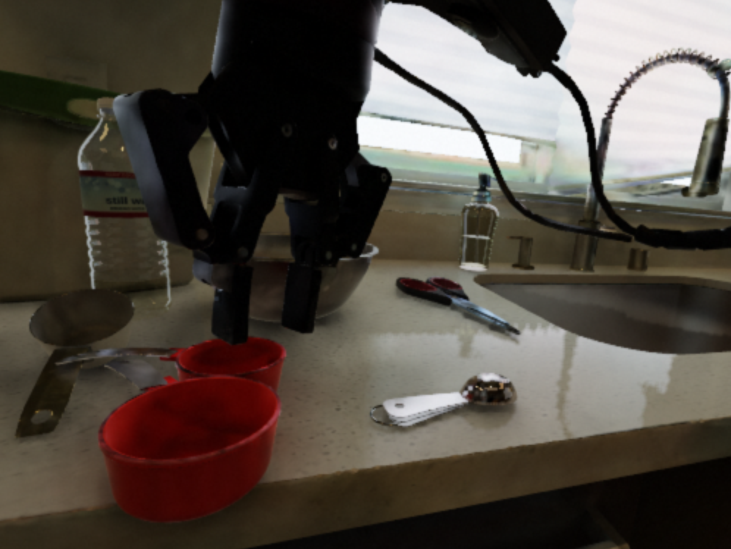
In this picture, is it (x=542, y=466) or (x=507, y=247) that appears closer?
(x=542, y=466)

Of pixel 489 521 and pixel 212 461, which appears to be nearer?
pixel 212 461

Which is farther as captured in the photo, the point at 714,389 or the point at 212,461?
the point at 714,389

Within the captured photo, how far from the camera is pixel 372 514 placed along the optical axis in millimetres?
213

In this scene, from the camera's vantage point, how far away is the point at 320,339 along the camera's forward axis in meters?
0.38

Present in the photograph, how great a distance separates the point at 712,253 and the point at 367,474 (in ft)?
4.25

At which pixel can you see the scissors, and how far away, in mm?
(427, 288), 565 mm

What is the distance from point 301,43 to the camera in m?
0.16

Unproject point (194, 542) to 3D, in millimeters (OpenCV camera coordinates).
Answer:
(-77, 124, 198)

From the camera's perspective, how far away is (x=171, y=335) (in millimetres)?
378

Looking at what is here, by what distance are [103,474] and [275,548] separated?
9.4 centimetres

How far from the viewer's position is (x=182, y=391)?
0.23 metres

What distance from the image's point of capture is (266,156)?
0.17 m

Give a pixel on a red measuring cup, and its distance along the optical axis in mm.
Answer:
[159, 435], 220 mm

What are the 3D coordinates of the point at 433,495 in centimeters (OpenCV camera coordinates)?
(4.1, 12.4, 21.8)

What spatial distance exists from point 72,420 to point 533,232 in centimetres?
87.5

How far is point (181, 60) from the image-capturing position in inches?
28.19

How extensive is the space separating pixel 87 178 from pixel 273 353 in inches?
9.41

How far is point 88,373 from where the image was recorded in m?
0.30
